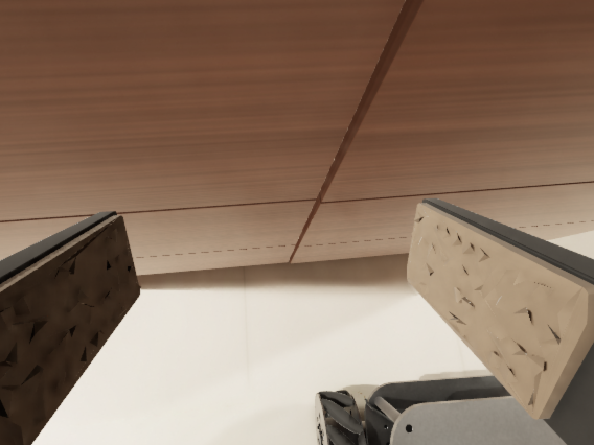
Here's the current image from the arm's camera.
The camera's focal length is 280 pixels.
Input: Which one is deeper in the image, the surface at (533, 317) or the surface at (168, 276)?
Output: the surface at (168, 276)
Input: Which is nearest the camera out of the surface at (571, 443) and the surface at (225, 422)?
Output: the surface at (571, 443)
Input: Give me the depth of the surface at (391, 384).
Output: about 62.7 centimetres
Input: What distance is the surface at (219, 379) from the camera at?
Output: about 73.4 centimetres
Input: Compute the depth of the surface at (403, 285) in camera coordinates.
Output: about 85.3 centimetres
